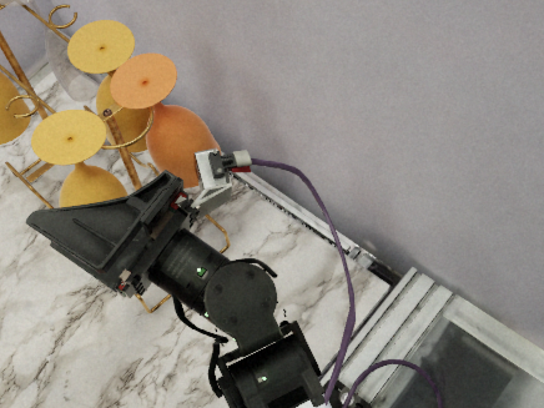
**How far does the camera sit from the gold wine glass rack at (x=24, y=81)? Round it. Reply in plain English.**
Roughly 97cm from the viewpoint.

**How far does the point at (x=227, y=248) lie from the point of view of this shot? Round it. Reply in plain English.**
Maybe 105cm.

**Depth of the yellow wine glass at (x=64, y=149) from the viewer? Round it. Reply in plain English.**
74cm, roughly.

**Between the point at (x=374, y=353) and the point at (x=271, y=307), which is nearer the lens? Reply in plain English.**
That's the point at (x=271, y=307).

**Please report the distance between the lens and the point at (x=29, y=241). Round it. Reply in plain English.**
110cm or so.

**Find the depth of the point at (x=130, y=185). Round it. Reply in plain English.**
113cm, roughly.

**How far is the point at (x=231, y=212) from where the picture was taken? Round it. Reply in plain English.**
Approximately 109cm.

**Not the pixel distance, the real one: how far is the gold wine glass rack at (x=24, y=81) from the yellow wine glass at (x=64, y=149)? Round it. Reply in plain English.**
I'd say 27cm.

